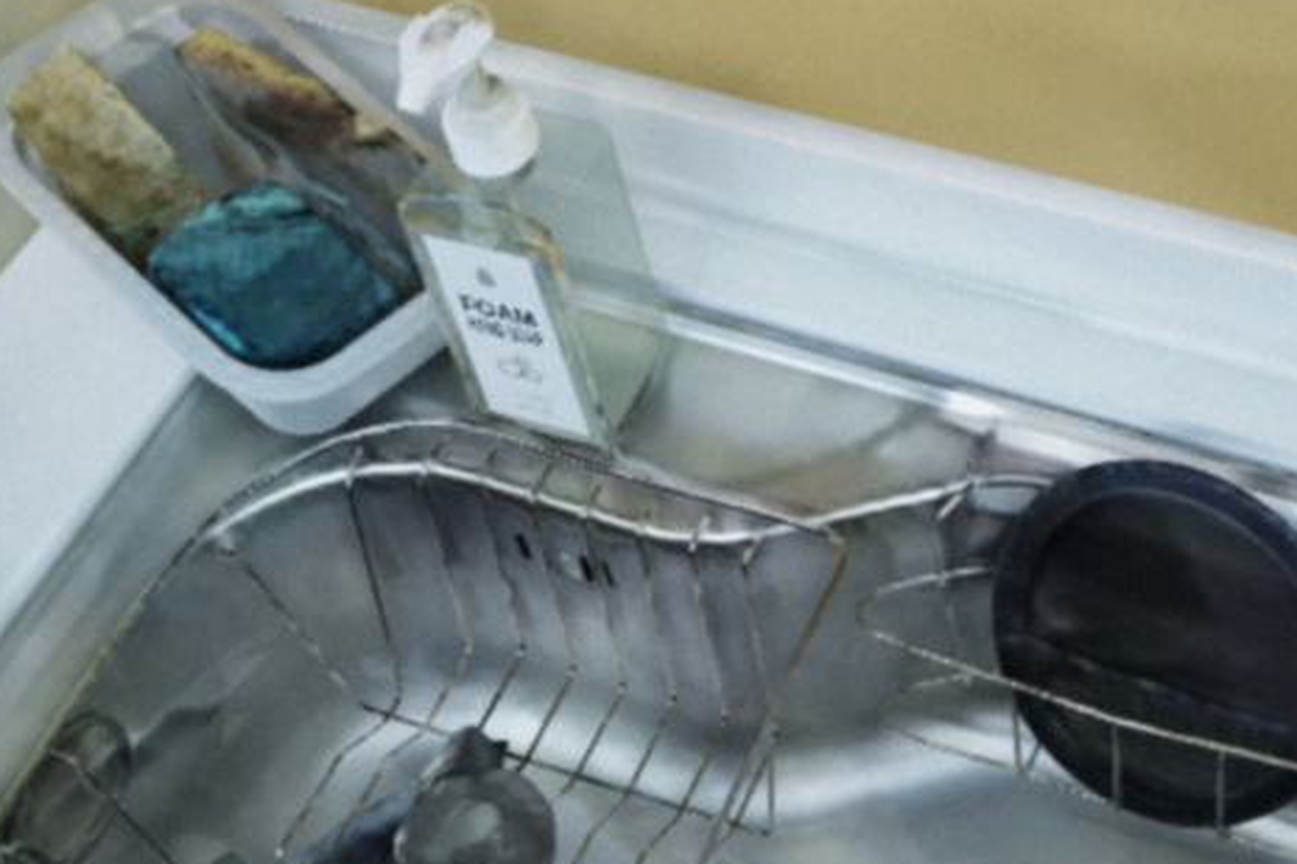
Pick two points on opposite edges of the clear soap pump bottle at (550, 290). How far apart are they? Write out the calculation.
True size ≈ 8.7 cm
Opposite edges: (442, 328), (648, 257)
Size in the image = √((648 - 442)² + (328 - 257)²) = 218 px
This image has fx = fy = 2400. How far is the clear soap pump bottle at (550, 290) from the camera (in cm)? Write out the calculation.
Distance = focal length · true size / size in the image = 2400 · 8.7 / 218 = 95.8 cm
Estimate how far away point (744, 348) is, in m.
1.03
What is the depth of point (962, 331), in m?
1.01
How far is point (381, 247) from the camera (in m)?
1.01
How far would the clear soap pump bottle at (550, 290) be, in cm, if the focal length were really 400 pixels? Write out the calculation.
Distance = focal length · true size / size in the image = 400 · 8.7 / 218 = 16.0 cm
